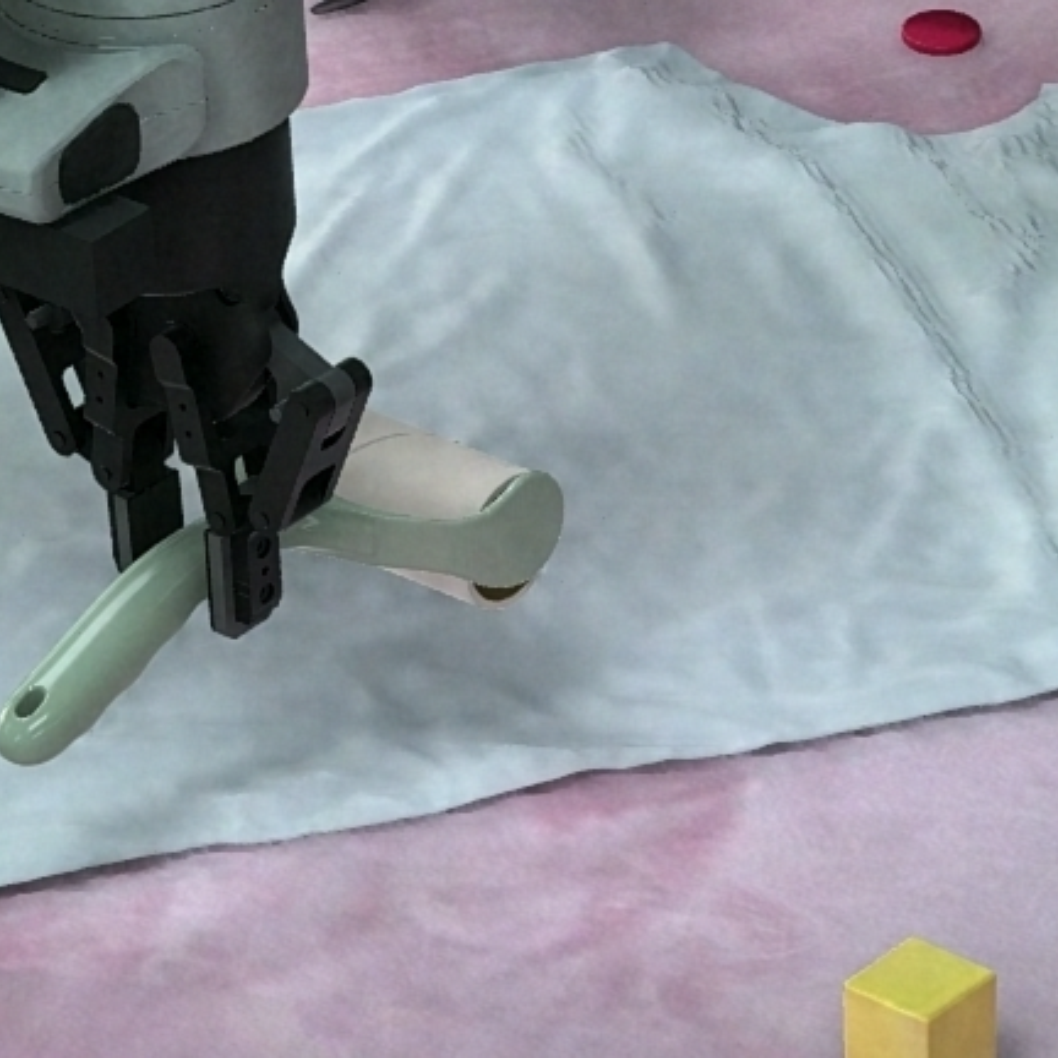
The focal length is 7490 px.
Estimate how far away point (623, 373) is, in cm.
250.2
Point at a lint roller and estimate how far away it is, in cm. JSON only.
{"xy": [79, 682], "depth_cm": 220.6}
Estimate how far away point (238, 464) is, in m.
2.276
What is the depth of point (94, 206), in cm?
210.7
